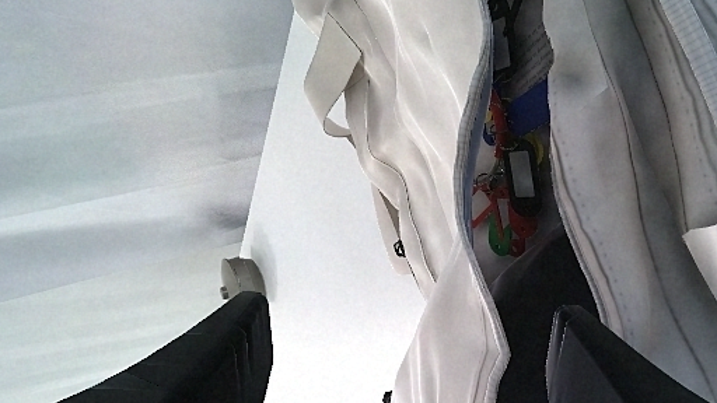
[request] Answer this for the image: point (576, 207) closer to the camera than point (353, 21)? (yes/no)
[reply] Yes.
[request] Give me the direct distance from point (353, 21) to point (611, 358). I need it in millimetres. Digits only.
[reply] 342
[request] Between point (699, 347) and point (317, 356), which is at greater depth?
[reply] point (317, 356)
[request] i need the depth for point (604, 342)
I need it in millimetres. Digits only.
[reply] 93
